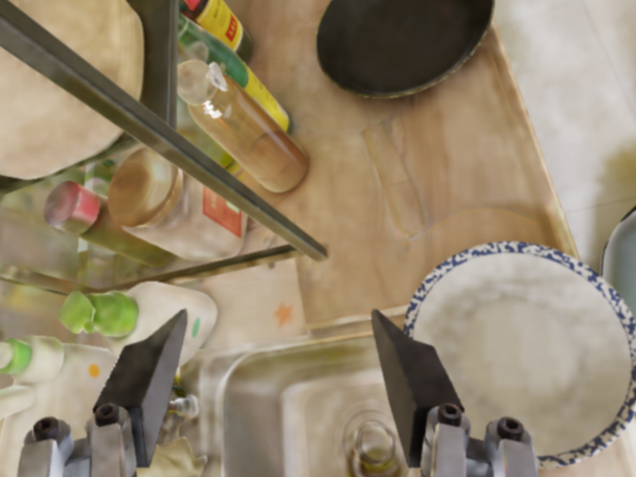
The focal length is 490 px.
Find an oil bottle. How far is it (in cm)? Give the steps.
Pixel: (246, 123)
Opposite edges: (218, 144), (258, 104)
Size in pixels = sqrt((258 - 218)^2 + (144 - 104)^2) = 57 px
True size: about 6.1 cm
Depth = focal length * true size / size in pixels = 490 * 6.1 / 57 = 52.4 cm
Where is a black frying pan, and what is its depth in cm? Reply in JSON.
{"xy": [410, 31], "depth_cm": 63.6}
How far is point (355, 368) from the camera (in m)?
0.709
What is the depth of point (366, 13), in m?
0.674
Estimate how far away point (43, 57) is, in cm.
24.4
